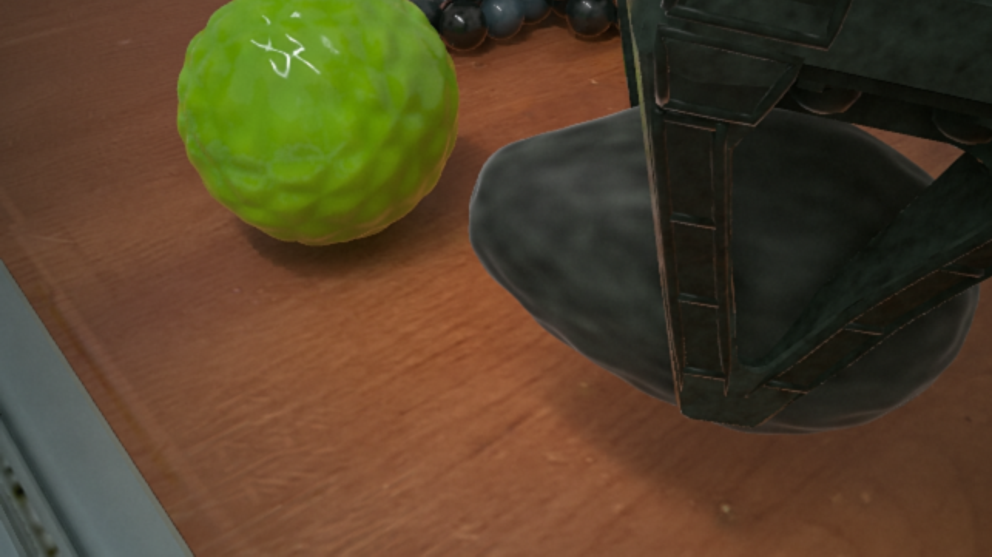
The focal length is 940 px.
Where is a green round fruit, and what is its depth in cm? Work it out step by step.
Position in the image: (276, 141)
Endpoints: (202, 181), (436, 31)
Apparent span = sqrt((436 - 202)^2 + (181 - 31)^2) = 278 px
Real span ≈ 6.9 cm
Depth = focal length * real span / apparent span = 940 * 6.9 / 278 = 23.3 cm
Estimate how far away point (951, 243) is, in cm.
12.1
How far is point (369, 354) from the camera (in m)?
0.229
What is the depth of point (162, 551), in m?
0.197
